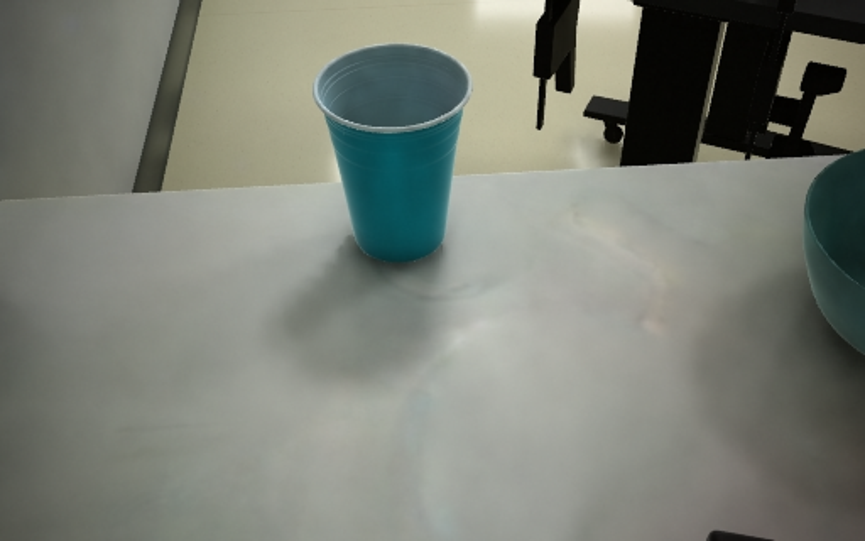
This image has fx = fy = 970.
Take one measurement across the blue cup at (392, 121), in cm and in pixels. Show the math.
Physical size: about 13.9 cm
Edges: (392, 43), (392, 262)
Apparent size = 262 - 43 = 219 px
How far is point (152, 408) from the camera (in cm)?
55.6
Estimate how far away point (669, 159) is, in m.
1.091
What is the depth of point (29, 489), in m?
0.517
